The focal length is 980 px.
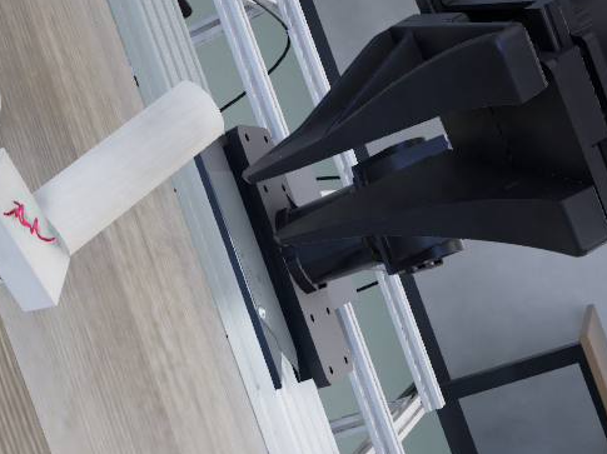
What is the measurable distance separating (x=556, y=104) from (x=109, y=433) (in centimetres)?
28.2

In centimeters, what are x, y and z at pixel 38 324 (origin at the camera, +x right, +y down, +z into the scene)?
(-12.2, 4.5, 44.8)

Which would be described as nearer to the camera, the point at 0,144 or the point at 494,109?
the point at 494,109

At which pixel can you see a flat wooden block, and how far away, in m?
[36,255], 0.382 m

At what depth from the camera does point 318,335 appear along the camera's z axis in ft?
2.32

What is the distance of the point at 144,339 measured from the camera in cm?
53.2

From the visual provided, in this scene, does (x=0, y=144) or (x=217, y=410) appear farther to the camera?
(x=217, y=410)

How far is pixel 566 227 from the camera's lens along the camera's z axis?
0.965 ft

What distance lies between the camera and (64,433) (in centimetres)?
43.7

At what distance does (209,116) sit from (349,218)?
0.11 metres

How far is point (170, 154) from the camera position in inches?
16.68

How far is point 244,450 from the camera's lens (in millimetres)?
596

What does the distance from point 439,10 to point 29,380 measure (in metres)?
0.23

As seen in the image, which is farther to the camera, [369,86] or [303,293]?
[303,293]

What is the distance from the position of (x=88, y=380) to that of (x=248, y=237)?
0.798ft

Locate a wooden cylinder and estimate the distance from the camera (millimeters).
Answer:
[100,173], 408 millimeters

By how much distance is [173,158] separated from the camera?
425 millimetres

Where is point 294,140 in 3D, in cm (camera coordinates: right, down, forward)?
(-0.3, -3.2, 36.1)

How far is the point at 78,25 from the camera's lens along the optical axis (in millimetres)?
592
